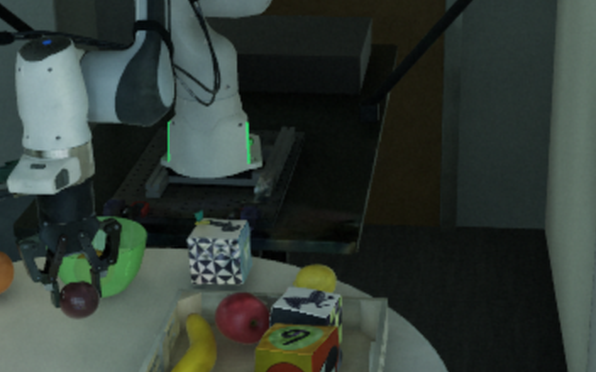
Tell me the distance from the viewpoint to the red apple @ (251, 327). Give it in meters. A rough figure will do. 1.7
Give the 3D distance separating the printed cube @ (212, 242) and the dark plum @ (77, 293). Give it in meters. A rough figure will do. 0.3
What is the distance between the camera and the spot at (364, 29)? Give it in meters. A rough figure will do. 3.0
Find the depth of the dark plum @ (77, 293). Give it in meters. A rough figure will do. 1.7
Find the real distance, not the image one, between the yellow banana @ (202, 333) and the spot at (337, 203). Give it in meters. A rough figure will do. 0.6
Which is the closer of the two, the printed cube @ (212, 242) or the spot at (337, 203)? printed cube @ (212, 242)
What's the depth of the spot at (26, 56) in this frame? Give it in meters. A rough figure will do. 1.6
